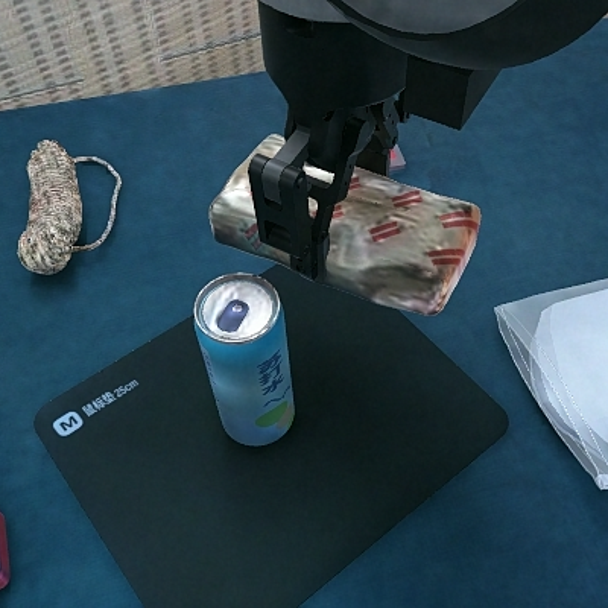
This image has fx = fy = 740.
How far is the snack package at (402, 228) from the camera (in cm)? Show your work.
True span: about 7.1 cm
Edge pixels: (377, 303), (416, 187)
Span in the image = sqrt((416 - 377)^2 + (303 - 187)^2) = 122 px
Distance from the camera = focal length * true span / span in the image = 740 * 7.1 / 122 = 43.1 cm
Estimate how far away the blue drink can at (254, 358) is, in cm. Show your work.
True span: about 5.4 cm
Edge pixels: (205, 364), (288, 354)
Span in the image = sqrt((288 - 205)^2 + (364 - 354)^2) = 84 px
Distance from the camera = focal length * true span / span in the image = 740 * 5.4 / 84 = 47.6 cm
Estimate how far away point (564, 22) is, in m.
0.158
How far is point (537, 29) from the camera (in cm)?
16.0
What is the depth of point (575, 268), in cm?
66.1
